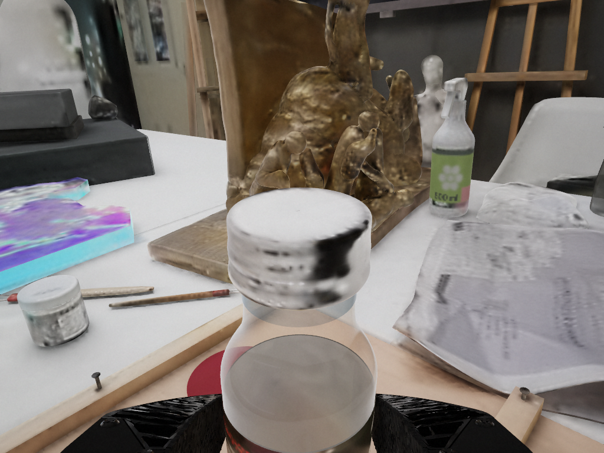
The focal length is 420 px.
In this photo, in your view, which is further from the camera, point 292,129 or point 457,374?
point 292,129

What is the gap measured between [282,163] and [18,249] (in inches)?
16.80

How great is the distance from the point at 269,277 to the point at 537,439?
1.027ft

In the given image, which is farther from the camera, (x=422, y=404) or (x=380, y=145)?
(x=380, y=145)

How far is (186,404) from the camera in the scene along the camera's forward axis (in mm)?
133

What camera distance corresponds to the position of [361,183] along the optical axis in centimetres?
68.9

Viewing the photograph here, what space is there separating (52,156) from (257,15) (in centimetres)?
65.9

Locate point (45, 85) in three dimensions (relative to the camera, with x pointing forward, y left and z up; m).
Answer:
(1.650, 1.000, 0.551)

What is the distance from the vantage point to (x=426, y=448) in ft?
0.324

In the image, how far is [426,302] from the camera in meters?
0.461

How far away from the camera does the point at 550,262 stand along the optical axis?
0.536 m

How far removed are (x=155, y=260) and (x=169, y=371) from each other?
26.9 cm

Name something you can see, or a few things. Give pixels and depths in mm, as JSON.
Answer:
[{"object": "white green spray bottle", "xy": [456, 151], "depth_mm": 690}, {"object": "colourful irregular slab", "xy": [43, 244], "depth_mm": 649}, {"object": "dark grey block", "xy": [17, 113], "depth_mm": 1091}]

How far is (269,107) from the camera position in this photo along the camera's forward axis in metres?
0.690

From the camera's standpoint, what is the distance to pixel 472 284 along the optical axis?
515 millimetres

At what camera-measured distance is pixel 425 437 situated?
105 millimetres

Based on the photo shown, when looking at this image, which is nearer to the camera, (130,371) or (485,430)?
(485,430)

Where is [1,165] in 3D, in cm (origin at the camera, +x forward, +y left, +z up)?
(96.8, 68.8, 14.0)
